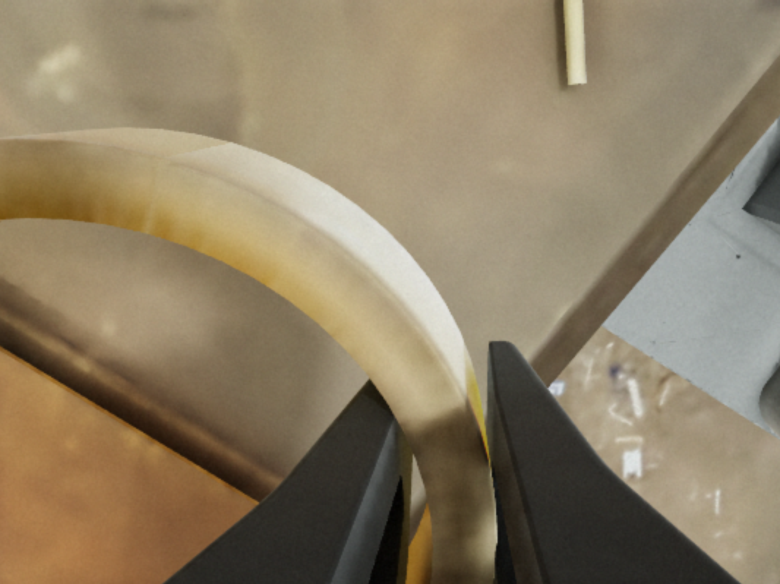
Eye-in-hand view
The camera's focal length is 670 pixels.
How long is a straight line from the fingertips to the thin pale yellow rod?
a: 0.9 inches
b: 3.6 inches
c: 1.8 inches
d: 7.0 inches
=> b
